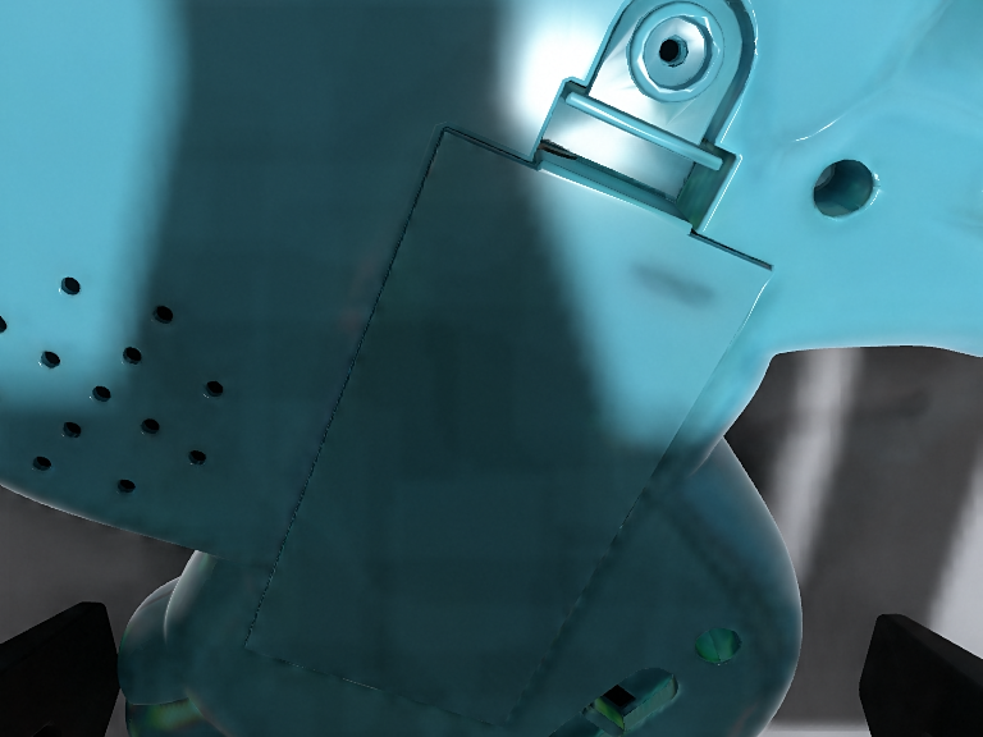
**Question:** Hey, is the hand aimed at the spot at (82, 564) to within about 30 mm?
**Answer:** nope

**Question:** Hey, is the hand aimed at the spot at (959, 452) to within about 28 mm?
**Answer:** nope

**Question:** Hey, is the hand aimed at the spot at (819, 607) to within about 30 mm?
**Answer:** nope

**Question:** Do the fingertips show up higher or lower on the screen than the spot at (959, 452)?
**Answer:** lower

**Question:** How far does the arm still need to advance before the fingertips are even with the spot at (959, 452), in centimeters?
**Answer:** around 1.2 cm

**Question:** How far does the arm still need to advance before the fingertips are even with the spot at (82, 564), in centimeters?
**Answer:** around 1.0 cm

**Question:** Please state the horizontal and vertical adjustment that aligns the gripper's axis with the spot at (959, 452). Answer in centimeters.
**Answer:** 6.3 cm right, then 2.3 cm up

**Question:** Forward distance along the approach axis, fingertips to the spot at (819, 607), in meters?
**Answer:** around 0.012 m

